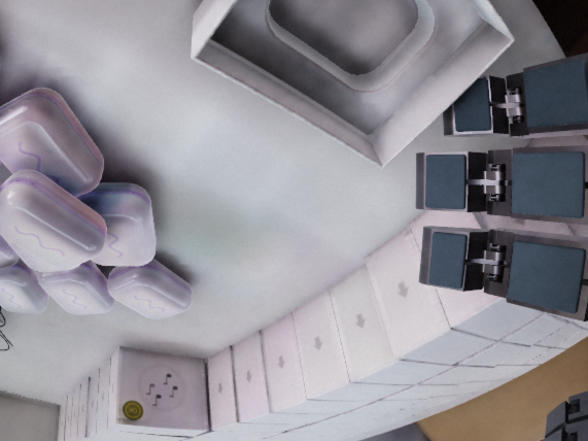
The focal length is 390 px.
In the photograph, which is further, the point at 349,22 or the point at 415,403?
the point at 415,403

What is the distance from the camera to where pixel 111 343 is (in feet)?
1.236

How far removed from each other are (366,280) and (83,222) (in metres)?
0.220

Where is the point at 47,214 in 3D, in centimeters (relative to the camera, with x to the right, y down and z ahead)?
(-11.3, -0.1, 15.5)

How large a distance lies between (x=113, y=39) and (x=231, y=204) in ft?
0.405

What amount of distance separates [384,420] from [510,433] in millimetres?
316

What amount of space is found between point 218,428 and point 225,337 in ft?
0.332

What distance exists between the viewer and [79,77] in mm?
155

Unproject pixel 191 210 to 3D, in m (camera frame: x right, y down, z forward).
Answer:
(-0.064, -0.006, 0.238)

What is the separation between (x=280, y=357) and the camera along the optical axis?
35.3 centimetres

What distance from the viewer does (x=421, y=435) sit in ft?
4.205

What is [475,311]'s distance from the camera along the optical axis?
0.225 m

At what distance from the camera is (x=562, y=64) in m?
0.111

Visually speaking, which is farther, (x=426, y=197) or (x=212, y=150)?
(x=212, y=150)

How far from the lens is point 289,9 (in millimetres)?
140

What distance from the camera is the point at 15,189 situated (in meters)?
0.145

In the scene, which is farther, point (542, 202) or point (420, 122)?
point (420, 122)

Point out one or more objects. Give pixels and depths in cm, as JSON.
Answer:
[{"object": "box", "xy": [312, 349], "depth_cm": 32.8}]
